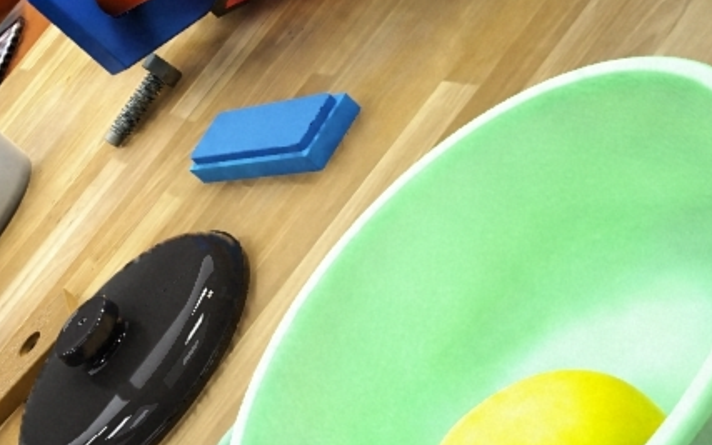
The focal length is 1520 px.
Q1. What is the depth value of pixel [17, 405]? (Unit: millimetres)
A1. 652 millimetres

Q2. How far does the black pot lid at [162, 325] lie from the point of view of this shot? (Unit: millimetres)
A2. 558 millimetres

Q3. Depth estimate for the blue block at [309, 139], please. (Unit: millimetres)
A3. 586 millimetres

Q4. What's the distance to the grey bolt at [167, 72] from the camera position? (Unit: millimetres)
A4. 769 millimetres

Q5. Which is farther away in this picture, pixel [192, 182] or pixel [459, 405]?
A5. Pixel [192, 182]

